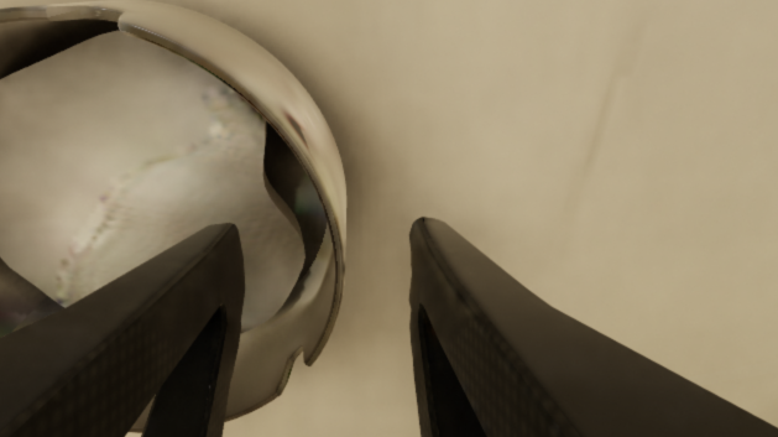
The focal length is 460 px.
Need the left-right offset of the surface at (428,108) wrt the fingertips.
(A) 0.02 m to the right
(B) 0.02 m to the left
A
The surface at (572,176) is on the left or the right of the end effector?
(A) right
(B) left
A
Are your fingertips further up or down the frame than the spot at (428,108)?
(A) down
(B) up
A
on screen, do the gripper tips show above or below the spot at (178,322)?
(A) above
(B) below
A
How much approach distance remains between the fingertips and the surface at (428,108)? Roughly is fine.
0.03 m
